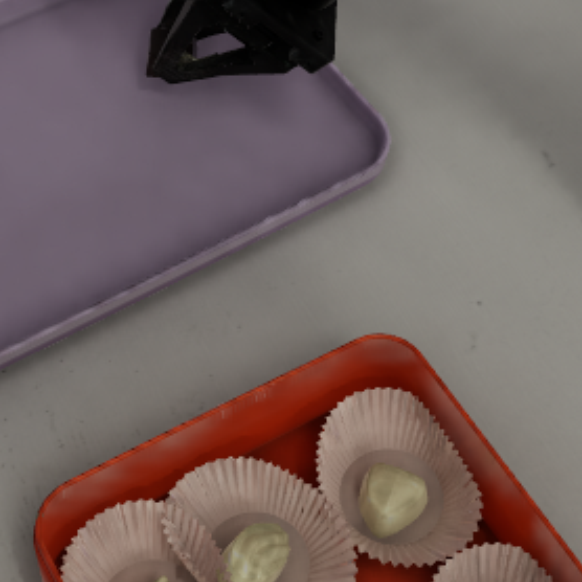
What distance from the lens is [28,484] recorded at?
0.604m

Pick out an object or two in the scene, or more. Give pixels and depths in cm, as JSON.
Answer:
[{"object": "white rounded triangular chocolate", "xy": [394, 509], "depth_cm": 58.2}, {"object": "white paper cup", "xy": [367, 442], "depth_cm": 61.7}, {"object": "white oval chocolate", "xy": [271, 549], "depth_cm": 56.7}]

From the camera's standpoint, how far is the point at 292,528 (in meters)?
0.594

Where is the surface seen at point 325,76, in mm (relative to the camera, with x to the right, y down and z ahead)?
(20, -123, 748)

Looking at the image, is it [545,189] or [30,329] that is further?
[545,189]

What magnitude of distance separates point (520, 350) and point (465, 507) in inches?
4.04

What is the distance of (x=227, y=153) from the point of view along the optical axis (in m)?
0.719

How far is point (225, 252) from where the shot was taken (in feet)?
2.213

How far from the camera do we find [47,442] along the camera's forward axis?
24.26 inches

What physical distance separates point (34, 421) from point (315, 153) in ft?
0.704

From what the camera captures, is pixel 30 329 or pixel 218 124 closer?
pixel 30 329

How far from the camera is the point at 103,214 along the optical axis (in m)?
0.691

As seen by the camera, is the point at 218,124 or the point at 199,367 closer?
the point at 199,367

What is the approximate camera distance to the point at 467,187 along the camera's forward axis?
0.716 meters

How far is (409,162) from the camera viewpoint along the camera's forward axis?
0.724m

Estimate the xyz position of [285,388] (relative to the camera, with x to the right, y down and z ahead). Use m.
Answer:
(-0.002, 0.043, 0.588)

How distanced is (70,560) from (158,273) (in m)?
0.157

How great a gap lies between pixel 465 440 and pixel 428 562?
0.054 metres
